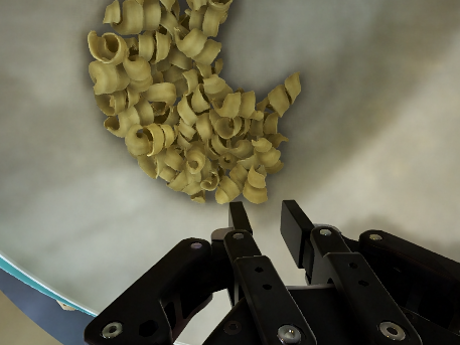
how much further does the gripper need to advance to be level with the spot at (394, 80)
Reply in plain English.
5.1 centimetres along the approach axis.
What's the distance from my viewpoint to the spot at (226, 77)? Reply in plain English.
Approximately 23.4 centimetres.
Work out how much the end effector should move sideways and vertically to point at the spot at (226, 77). Reply in plain English.
Go 1.2 centimetres to the left and 7.1 centimetres up.
Which way is the spot at (394, 80), left or right of the gripper jaws? Reply in plain English.
Right.
What left-right and up-down translation of the end effector aligns it with the spot at (36, 220), leaving depth alone? Reply in plain English.
Slide 13.8 centimetres to the left and 0.9 centimetres down.
you need to point at the spot at (394, 80) - up or down in your camera picture? Reply in plain English.
Head up to aim at the spot at (394, 80).
Quick check: fingertips to the spot at (36, 220), along the approach axis, how far? Reply in plain English.
Roughly 2.0 centimetres ahead of the tips.
